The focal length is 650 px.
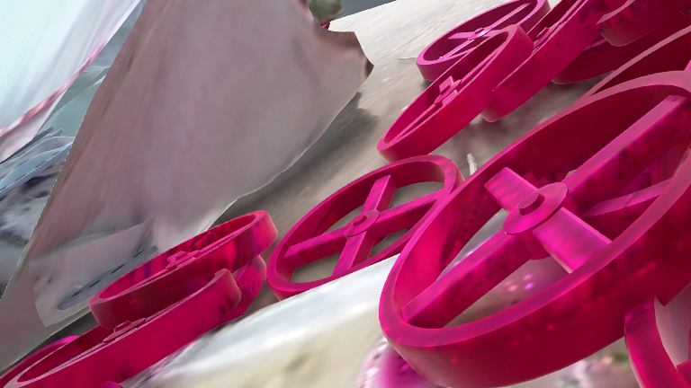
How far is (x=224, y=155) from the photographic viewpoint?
26.1 centimetres

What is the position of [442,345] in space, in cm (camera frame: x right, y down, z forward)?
(1.3, 2.0, 8.7)

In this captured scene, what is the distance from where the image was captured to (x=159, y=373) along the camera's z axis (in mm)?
154

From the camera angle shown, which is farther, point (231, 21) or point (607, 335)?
point (231, 21)

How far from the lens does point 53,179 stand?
31.2 centimetres

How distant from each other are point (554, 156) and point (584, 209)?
0.03 m

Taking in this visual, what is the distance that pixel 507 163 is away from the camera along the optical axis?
13.2 cm

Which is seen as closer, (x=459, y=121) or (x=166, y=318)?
(x=166, y=318)

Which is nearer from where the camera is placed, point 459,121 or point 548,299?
point 548,299

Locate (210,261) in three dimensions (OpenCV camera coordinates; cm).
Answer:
(-3.9, 2.0, 18.7)

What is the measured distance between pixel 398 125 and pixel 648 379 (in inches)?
7.42

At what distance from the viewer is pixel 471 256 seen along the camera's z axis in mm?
109

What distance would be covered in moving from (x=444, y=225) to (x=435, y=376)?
43 mm

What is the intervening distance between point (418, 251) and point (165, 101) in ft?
0.50

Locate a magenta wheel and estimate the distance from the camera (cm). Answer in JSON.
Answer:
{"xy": [456, 91], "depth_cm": 21.8}

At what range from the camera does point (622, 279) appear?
2.92 inches

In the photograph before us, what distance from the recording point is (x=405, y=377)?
4.01 inches

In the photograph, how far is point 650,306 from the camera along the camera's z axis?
0.242 ft
